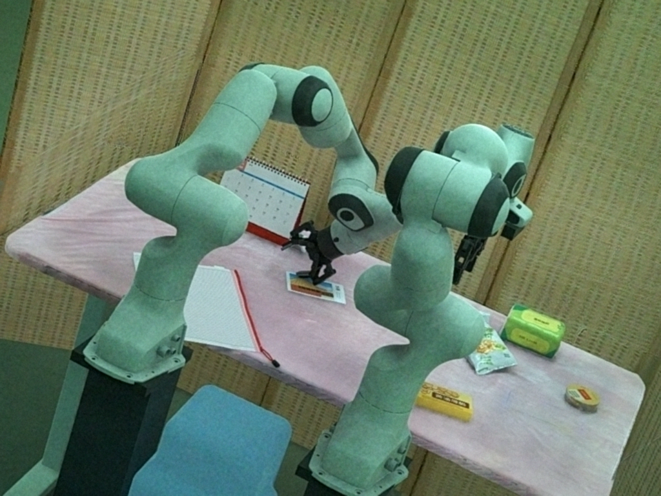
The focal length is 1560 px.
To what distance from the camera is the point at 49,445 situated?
12.776 ft

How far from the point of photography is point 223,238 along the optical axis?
294.9 cm

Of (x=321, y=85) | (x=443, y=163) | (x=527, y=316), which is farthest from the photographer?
(x=527, y=316)

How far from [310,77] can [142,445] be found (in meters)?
0.82

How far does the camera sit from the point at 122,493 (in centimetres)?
320.6

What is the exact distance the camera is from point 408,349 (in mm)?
2880

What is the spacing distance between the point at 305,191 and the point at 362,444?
971 millimetres

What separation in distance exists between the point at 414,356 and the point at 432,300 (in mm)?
169

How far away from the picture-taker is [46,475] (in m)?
3.89

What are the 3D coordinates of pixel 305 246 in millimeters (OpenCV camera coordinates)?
(-57, -4, 3608)

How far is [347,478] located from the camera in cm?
290.6

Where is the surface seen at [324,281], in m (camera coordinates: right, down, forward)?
(-0.014, 0.078, 3.674)

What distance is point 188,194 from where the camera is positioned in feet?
9.68

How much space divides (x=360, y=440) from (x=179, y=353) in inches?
17.51

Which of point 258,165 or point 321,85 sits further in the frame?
point 258,165

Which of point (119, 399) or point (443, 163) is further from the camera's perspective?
point (119, 399)

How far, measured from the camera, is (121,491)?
10.464 feet
